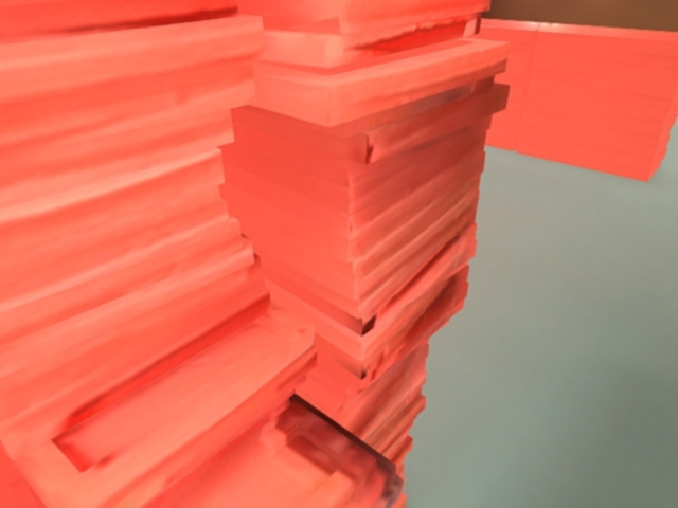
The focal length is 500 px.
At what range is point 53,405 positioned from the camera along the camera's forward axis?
334 millimetres

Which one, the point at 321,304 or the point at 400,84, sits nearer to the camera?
the point at 400,84

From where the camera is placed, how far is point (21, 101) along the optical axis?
222 millimetres

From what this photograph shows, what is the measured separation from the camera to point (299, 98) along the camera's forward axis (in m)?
0.289

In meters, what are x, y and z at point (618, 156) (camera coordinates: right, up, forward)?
(1.101, 0.386, 1.978)

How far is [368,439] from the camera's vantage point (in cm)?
67.8

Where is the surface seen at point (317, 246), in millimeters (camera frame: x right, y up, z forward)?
(-19, 7, 444)

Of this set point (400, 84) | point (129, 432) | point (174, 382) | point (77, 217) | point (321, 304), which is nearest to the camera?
point (77, 217)

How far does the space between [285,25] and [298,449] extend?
397 millimetres

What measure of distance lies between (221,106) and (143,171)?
6.1 centimetres

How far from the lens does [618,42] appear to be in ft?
6.016

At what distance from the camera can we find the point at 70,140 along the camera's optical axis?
0.244 metres

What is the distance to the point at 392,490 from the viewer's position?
508 mm

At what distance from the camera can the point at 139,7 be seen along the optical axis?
24.7 centimetres

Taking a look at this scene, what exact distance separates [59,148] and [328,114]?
0.452 feet

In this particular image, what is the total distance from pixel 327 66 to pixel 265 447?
0.377 meters

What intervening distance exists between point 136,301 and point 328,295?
0.199 m

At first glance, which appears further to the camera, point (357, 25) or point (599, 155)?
point (599, 155)

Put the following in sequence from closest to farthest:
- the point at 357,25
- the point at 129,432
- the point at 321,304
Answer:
the point at 357,25
the point at 129,432
the point at 321,304

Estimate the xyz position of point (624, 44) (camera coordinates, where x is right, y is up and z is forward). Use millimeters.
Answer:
(1037, 760, 1823)

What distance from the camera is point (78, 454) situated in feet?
1.115

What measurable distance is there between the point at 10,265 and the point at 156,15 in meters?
0.148

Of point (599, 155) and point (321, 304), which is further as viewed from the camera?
point (599, 155)
